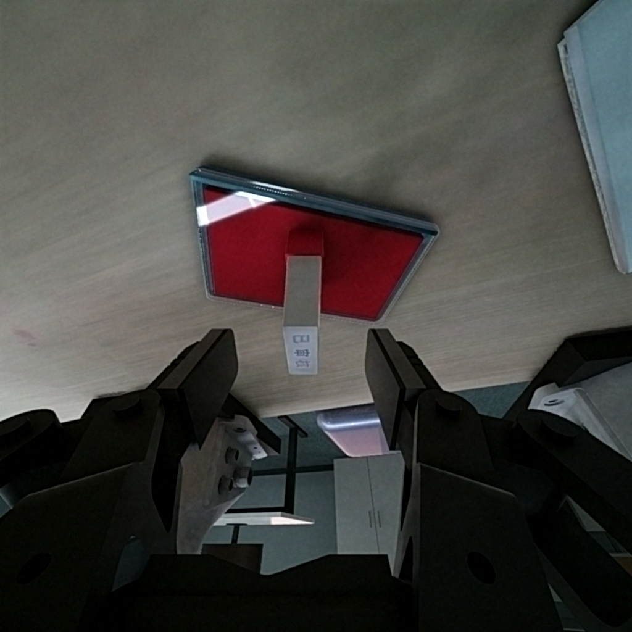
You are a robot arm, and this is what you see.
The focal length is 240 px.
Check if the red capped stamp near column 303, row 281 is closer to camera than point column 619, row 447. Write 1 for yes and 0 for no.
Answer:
1
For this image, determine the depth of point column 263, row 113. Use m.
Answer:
The camera is 0.101 m from point column 263, row 113.
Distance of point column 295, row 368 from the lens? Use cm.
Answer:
I'd estimate 10.6 cm.
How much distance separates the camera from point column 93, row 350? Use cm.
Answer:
That's 22.6 cm.
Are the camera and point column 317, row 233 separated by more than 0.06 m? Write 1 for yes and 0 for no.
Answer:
1
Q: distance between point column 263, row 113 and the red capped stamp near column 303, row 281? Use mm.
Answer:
Roughly 72 mm.
